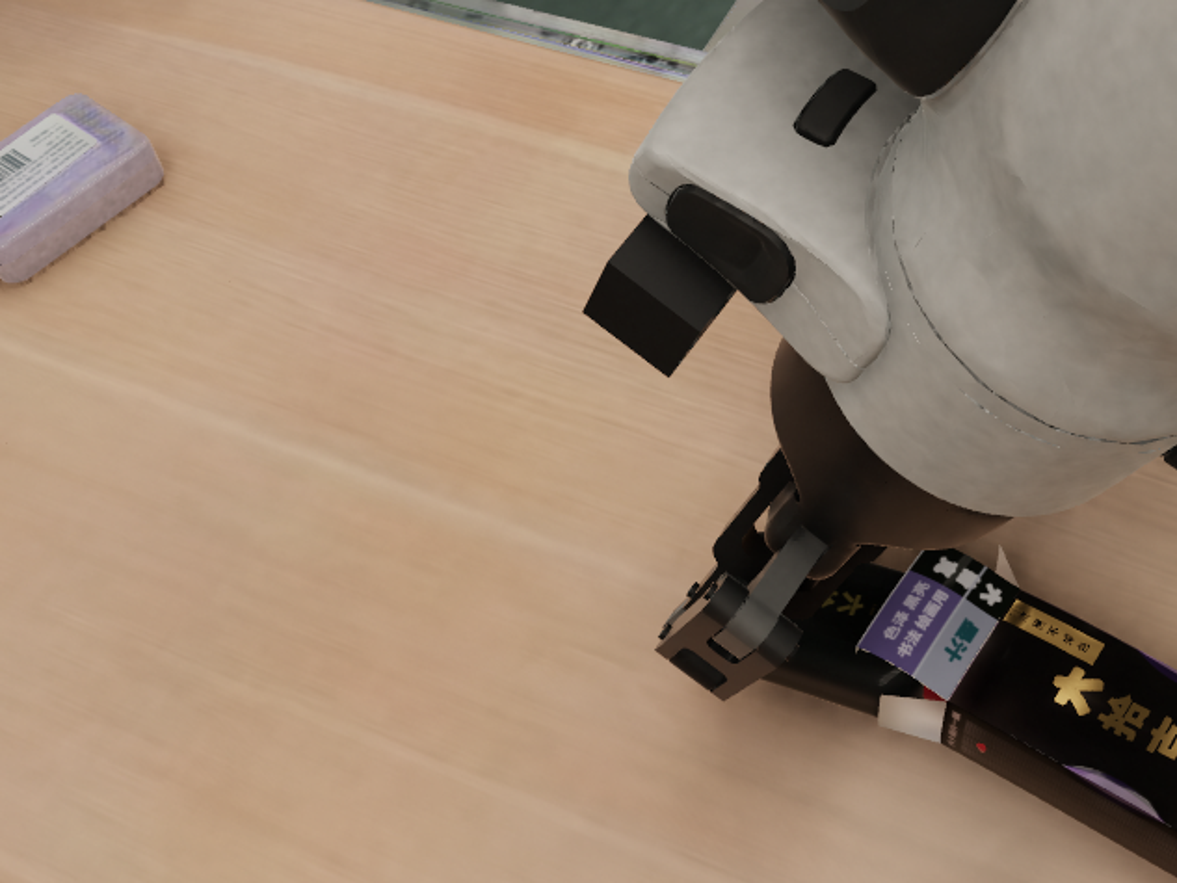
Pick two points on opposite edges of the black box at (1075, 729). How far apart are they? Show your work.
True span ≈ 5.8 cm
Endpoints: (1039, 799), (1121, 641)
Span in pixels = sqrt((1121 - 1039)^2 + (799 - 641)^2) = 178 px
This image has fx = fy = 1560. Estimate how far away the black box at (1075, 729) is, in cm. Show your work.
Depth = focal length * true span / span in pixels = 1560 * 5.8 / 178 = 50.8 cm
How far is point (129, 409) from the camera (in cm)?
63.2
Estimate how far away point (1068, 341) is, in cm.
28.1
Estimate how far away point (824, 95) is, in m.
0.33
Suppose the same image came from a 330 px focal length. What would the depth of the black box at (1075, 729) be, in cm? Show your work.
Depth = focal length * true span / span in pixels = 330 * 5.8 / 178 = 10.8 cm
